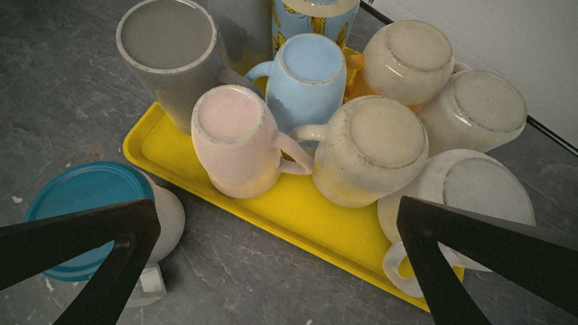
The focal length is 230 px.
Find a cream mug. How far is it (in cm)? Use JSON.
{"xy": [354, 143], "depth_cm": 17.7}
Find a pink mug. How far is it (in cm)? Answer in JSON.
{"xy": [223, 118], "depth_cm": 16.9}
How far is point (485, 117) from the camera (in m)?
0.211
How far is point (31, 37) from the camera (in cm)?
31.1
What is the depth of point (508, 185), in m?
0.178
